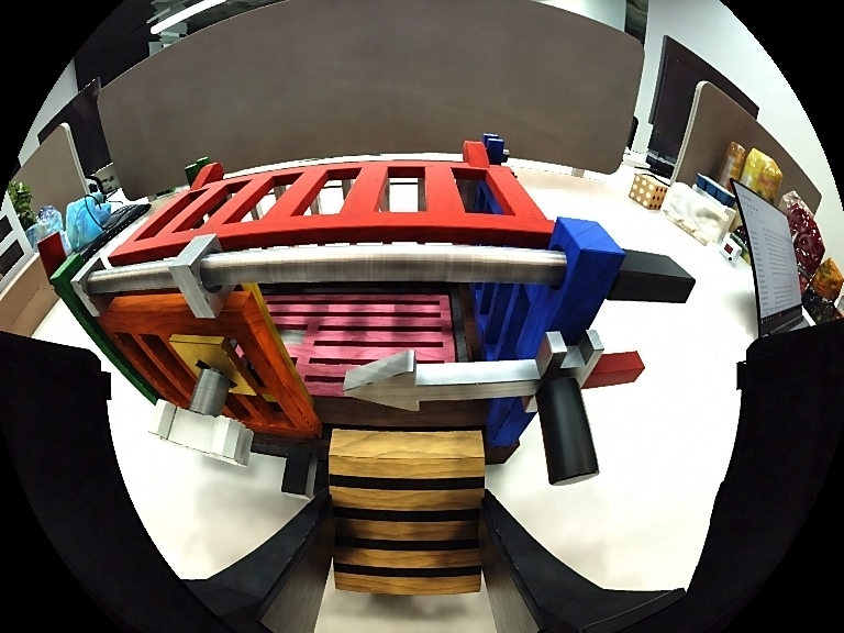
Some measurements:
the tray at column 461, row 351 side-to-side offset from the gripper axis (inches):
right by 1.1
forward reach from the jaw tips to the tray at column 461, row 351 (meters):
0.089
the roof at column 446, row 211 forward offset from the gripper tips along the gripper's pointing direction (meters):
0.018
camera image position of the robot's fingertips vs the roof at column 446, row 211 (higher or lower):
lower
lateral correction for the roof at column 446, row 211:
right
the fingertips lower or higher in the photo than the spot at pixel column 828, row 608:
higher
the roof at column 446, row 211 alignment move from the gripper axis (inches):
right by 0.5 and up by 4.0
